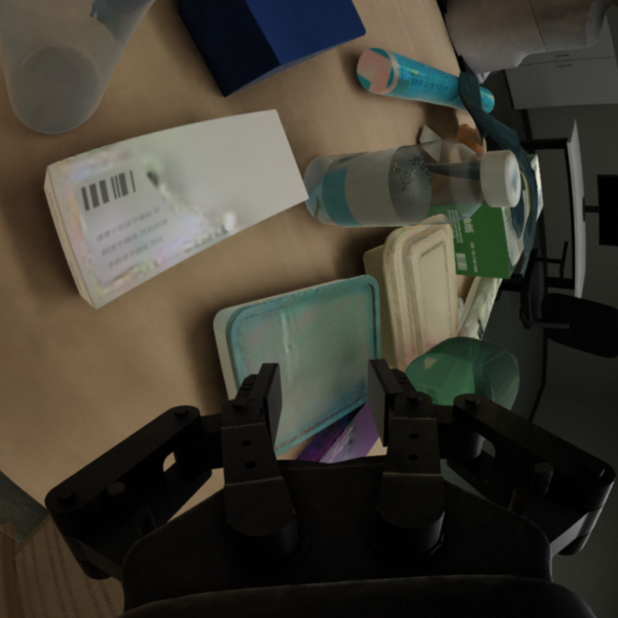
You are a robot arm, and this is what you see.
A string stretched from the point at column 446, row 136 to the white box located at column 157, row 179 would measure 41.7 centimeters.
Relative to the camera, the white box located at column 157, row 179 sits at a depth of 14.4 centimeters.
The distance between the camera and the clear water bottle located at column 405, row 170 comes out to 19.7 centimeters.
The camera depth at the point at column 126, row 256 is 14.1 centimeters.
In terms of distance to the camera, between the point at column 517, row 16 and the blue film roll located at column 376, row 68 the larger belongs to the point at column 517, row 16.
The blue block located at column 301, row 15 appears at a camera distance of 16.9 centimeters.
